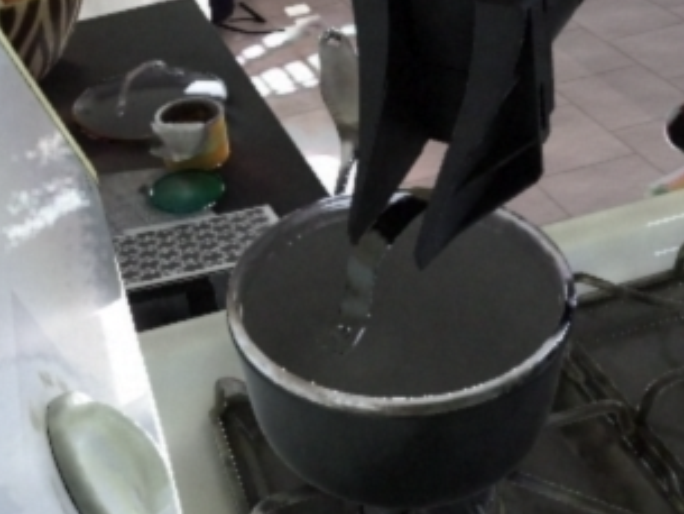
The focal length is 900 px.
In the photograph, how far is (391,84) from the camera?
42.1 cm

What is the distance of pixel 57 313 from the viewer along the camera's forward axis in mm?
301

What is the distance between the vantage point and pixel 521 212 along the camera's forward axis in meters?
2.255

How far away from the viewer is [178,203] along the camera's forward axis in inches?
40.34

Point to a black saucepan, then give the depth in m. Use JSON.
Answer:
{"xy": [433, 472], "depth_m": 0.413}

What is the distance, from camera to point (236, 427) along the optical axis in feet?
1.796

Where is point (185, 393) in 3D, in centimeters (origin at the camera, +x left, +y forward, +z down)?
(10.1, 57.0, 8.8)

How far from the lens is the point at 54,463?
22.9 cm

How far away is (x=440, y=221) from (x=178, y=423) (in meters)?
0.233

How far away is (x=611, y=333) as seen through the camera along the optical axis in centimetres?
61.8

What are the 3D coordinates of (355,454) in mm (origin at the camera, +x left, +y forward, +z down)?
(-5, 408, 89)

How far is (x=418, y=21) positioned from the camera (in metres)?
0.418
